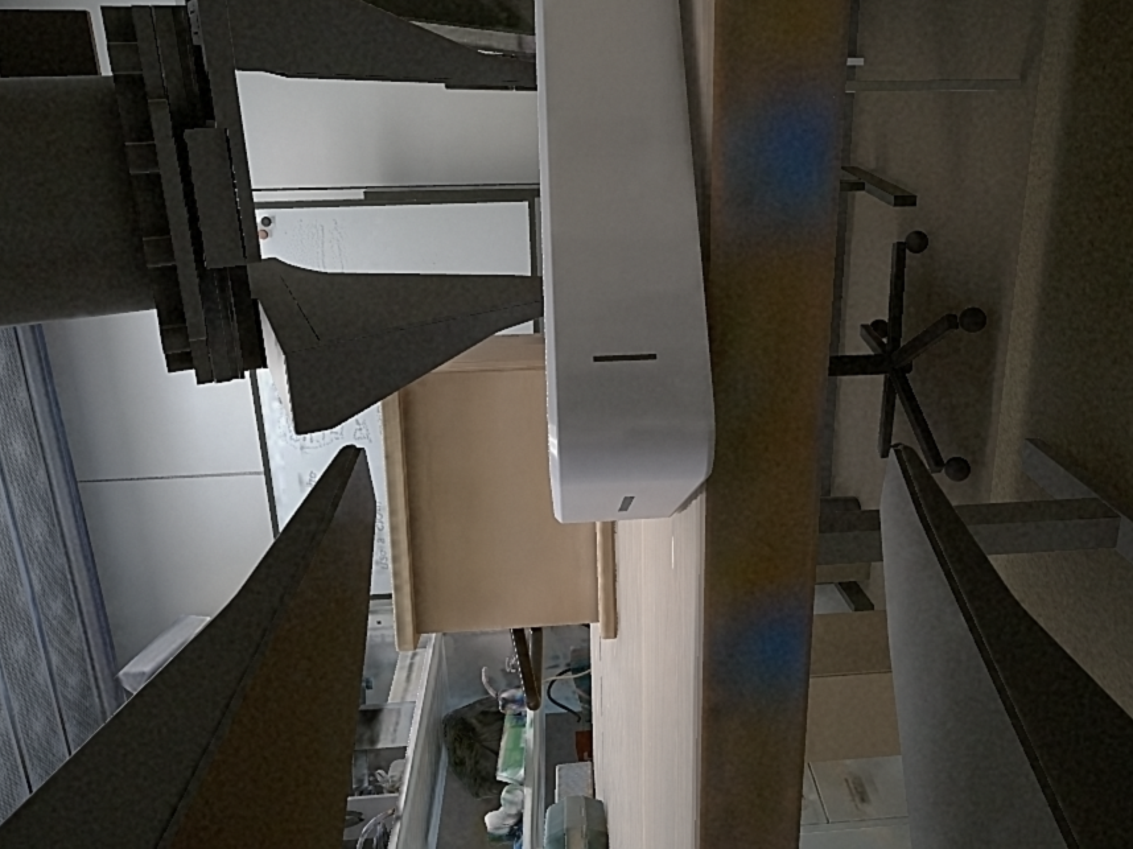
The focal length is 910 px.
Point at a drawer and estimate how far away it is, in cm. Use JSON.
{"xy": [530, 685], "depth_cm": 48.1}
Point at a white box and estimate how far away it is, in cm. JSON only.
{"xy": [625, 421], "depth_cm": 14.4}
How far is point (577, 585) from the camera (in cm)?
46.3
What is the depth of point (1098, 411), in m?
1.51
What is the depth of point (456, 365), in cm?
46.2
